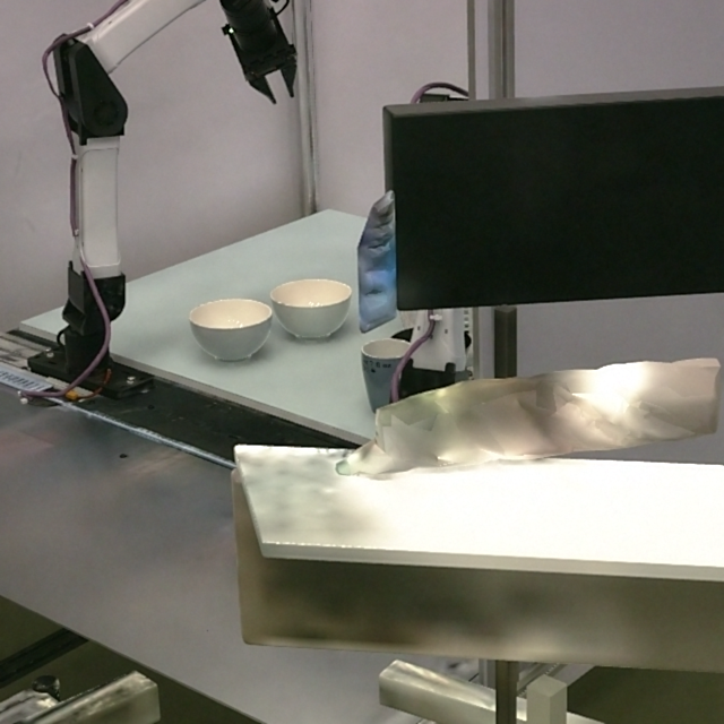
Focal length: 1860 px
1. I need to know: is the small white bowl at (318,306) over 5 ft from the camera? Write 1 for yes and 0 for no.
1
2. Find the depth of the spot at (199,663). In feet, please.
6.2 ft
3. Length of the straight line joining the spot at (86,86) and the small white bowl at (318,306) (feet)?
1.6 ft
